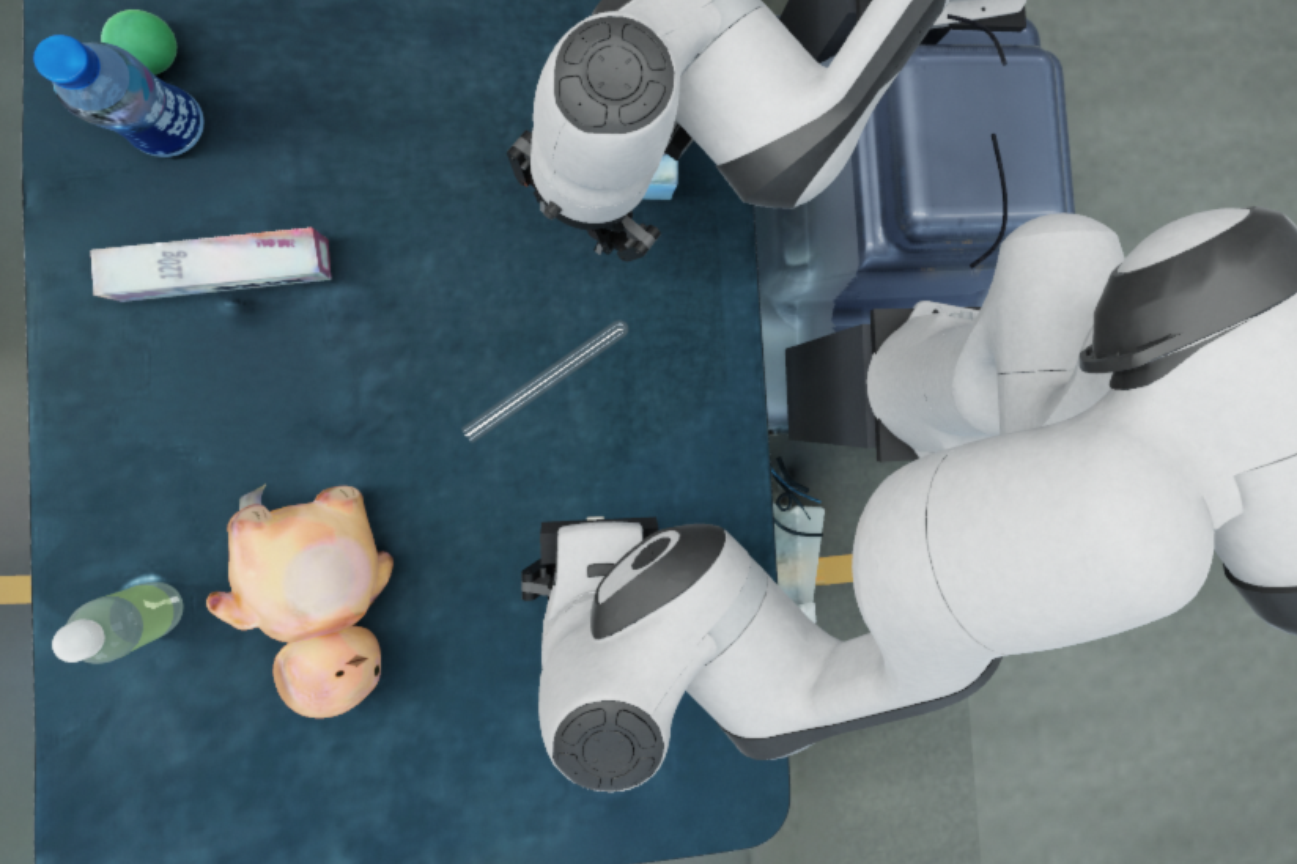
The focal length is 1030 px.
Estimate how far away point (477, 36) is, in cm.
109.5
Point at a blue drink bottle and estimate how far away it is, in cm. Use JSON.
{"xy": [158, 109], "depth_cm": 92.8}
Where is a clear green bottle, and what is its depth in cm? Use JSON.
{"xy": [156, 612], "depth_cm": 93.3}
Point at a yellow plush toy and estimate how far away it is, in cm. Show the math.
Pixel: (334, 564)
Endpoints: (285, 703), (309, 503)
Size in the image = sqrt((309 - 285)^2 + (703 - 503)^2) = 201 px
True size ≈ 17.9 cm
Distance from the camera = focal length * true size / size in the image = 1030 * 17.9 / 201 = 91.7 cm
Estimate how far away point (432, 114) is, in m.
1.079
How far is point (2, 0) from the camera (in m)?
1.674
